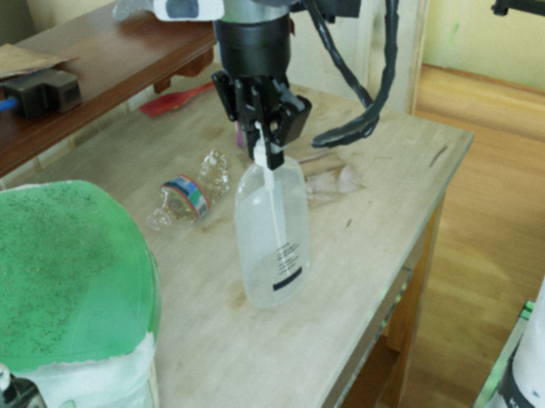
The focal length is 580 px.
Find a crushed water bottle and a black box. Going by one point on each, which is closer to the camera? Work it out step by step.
Crushed water bottle: at (202, 192), depth: about 94.5 cm
Black box: at (30, 87), depth: about 85.2 cm
Compare the depths: 85.2 < 94.5
Closer to the camera: black box
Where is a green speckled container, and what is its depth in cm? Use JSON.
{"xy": [98, 331], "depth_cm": 49.4}
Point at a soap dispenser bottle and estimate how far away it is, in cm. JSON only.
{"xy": [279, 233], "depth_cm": 70.4}
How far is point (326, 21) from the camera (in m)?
0.601
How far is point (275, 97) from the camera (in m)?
0.594
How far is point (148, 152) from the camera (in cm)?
109.1
